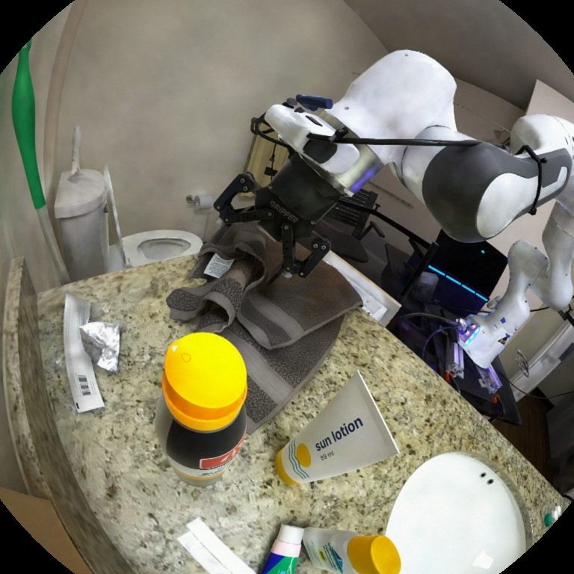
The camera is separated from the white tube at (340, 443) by 139 mm.
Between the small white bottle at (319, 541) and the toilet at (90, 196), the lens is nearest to the small white bottle.
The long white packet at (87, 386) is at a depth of 192 mm.
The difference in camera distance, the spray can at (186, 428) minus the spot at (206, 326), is -207 mm.
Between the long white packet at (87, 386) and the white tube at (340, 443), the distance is 262 mm.
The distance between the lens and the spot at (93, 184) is 648 mm.
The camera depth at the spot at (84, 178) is 674 mm.
